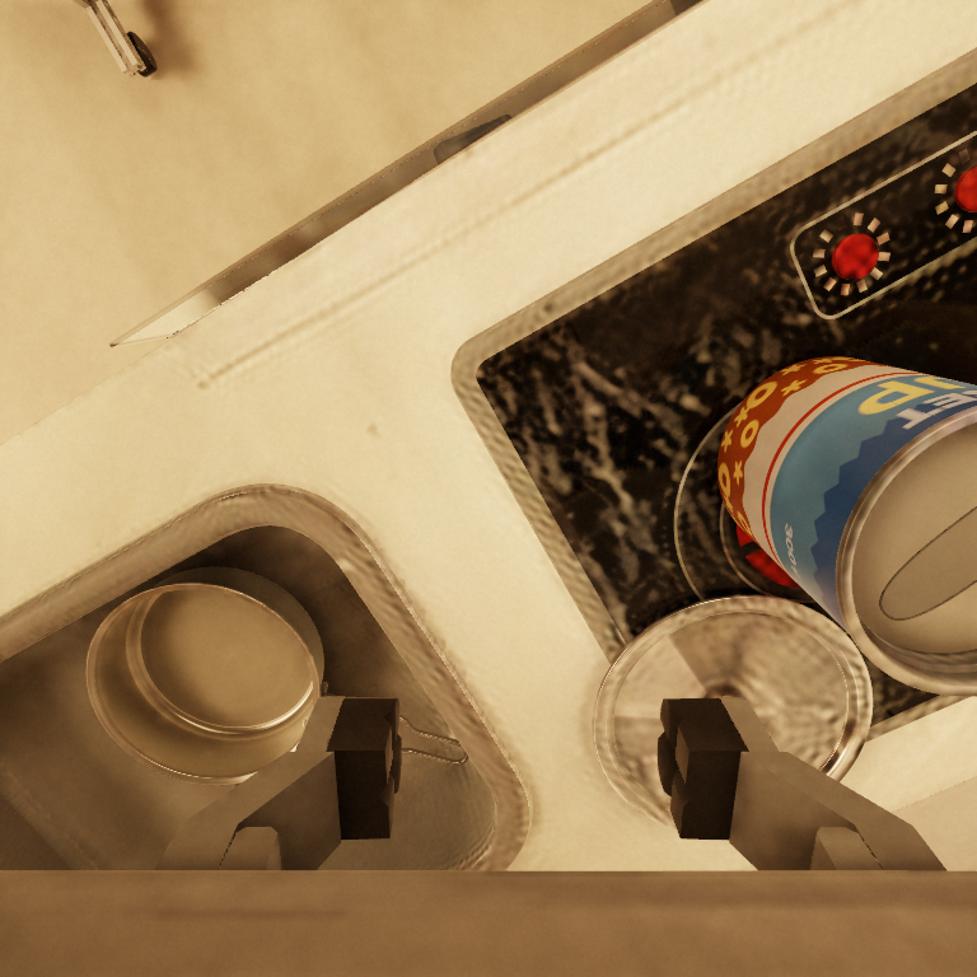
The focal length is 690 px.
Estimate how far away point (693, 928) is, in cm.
6.9
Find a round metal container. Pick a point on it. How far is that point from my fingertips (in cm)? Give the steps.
Where the fingertips would meet: pixel (529, 724), depth ~ 13.0 cm
Round metal container: pixel (241, 696), depth ~ 31.6 cm
Forward = object depth - fingertip depth = 31.6 - 13.0 = 18.6 cm
Right of the fingertips ~ -12.2 cm
Down from the fingertips ~ 5.1 cm
Straight-line distance = sqrt(forward**2 + right**2 + down**2) = sqrt(18.6**2 + (-12.2)**2 + 5.1**2) = 22.8 cm
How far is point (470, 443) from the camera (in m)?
0.22
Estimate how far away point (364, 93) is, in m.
0.79
